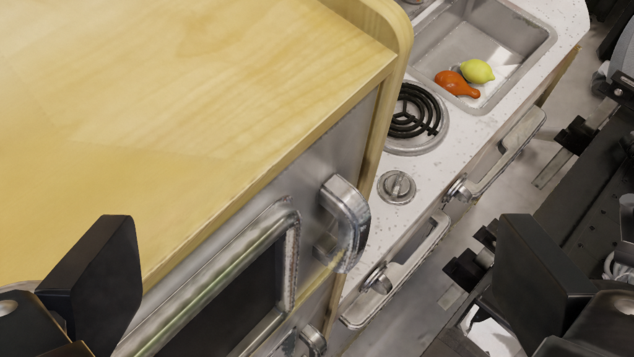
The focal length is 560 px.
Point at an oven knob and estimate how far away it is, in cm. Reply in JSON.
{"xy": [462, 190], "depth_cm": 79.9}
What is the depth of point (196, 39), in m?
0.279
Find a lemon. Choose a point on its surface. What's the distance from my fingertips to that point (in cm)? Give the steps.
Where the fingertips would meet: at (316, 221), depth ≈ 14.6 cm
Lemon: at (481, 71), depth ≈ 91.4 cm
Forward = object depth - fingertip depth = 91.4 - 14.6 = 76.8 cm
Right of the fingertips ≈ 26.9 cm
Down from the fingertips ≈ -18.6 cm
Straight-line distance = √(forward² + right² + down²) = √(76.8² + 26.9² + (-18.6)²) = 83.5 cm
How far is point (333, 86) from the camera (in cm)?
26.9
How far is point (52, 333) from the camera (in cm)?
8.1
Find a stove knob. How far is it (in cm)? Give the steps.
Location: (399, 188)
Opposite edges: (386, 192), (408, 179)
Span in the image = √((408 - 386)² + (192 - 179)²) = 26 px
True span ≈ 3.5 cm
Depth = focal length × true span / span in the image = 560 × 3.5 / 26 = 75.4 cm
